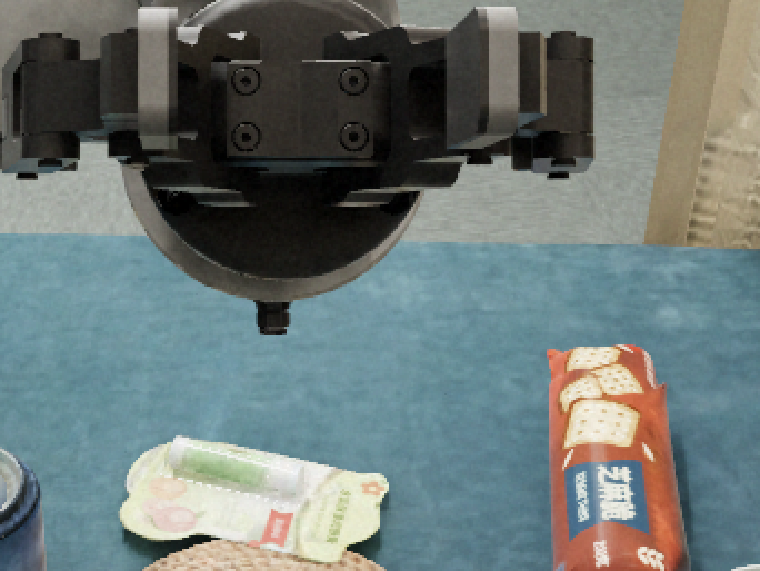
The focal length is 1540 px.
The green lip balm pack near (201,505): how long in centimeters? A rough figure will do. 13 centimetres.
